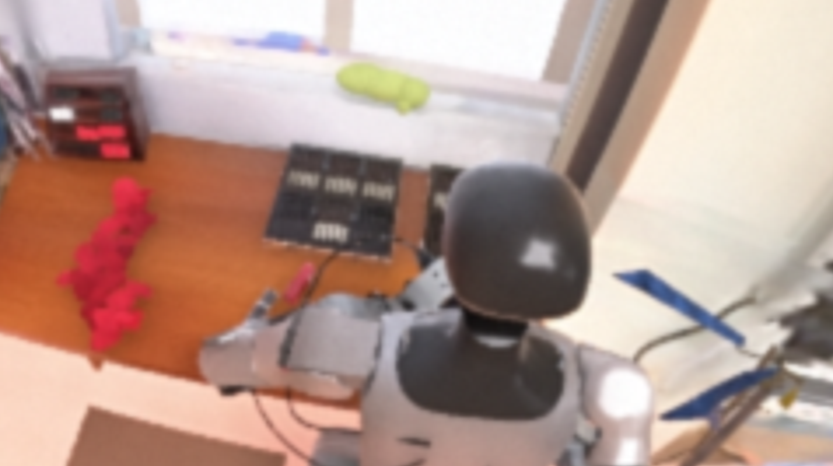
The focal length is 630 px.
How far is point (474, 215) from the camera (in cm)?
41.8
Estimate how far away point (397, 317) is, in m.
0.59
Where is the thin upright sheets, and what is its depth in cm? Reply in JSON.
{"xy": [22, 134], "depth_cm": 118.7}
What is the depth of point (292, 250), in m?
1.07
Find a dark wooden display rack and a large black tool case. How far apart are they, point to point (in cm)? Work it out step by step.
Dark wooden display rack: pixel (78, 96), depth ≈ 112.3 cm
Large black tool case: pixel (288, 208), depth ≈ 112.8 cm
Gap across the image ≈ 46.2 cm
Depth gap = 112.8 - 112.3 = 0.5 cm
Distance = √(gap across the image² + depth gap²) = √(46.2² + 0.5²) = 46.2 cm
